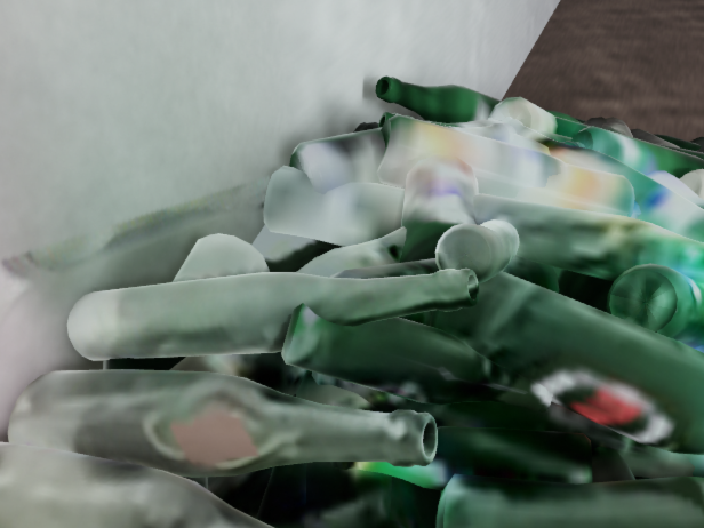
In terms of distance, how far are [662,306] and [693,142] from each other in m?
0.887

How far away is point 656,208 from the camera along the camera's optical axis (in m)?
0.689

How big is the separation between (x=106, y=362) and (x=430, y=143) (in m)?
0.331

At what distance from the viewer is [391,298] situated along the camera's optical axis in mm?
347

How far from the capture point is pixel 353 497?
1.314 ft

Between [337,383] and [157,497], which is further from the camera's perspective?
[337,383]

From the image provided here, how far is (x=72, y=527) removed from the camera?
0.317 metres

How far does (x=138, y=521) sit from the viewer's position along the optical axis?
1.015ft

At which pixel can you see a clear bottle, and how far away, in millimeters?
[178, 402], 367 millimeters

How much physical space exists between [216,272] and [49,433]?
0.154 m

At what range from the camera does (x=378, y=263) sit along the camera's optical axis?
50.6 cm

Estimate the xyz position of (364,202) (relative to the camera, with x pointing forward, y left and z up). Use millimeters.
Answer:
(623, -10, 54)

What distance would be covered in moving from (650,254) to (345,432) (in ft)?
0.754

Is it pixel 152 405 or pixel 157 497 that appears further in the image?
pixel 152 405

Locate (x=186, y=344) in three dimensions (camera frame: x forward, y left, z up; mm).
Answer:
(404, 94, -46)

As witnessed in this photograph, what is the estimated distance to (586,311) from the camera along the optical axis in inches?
15.11

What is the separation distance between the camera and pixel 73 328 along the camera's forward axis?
0.444 metres
